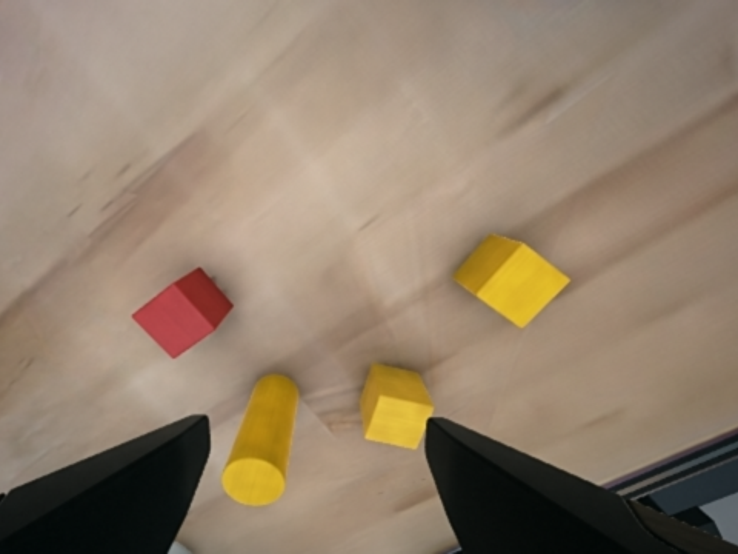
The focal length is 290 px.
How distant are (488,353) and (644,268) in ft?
0.300

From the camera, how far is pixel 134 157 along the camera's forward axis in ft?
0.419

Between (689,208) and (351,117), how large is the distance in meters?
0.177

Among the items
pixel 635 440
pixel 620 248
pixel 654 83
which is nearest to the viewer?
pixel 654 83

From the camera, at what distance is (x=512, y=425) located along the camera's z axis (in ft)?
0.691

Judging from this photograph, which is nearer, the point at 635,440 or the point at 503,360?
the point at 503,360

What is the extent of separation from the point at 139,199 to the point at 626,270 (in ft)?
0.868

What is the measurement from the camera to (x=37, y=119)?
0.115 metres

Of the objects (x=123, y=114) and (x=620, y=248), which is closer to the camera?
(x=123, y=114)

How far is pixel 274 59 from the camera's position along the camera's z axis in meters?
0.127

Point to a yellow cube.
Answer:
(500, 279)

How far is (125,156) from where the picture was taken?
0.416 feet

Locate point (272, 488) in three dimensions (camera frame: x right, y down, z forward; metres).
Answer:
(-0.046, 0.096, 0.125)

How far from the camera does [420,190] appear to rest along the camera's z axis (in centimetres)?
15.5

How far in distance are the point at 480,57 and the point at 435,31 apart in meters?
0.023

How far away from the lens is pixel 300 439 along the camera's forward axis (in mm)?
193

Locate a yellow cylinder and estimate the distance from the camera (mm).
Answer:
[255, 463], 120 mm

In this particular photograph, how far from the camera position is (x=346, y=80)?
135 millimetres

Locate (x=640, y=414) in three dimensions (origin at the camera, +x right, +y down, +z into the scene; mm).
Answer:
(165, 88, 220)
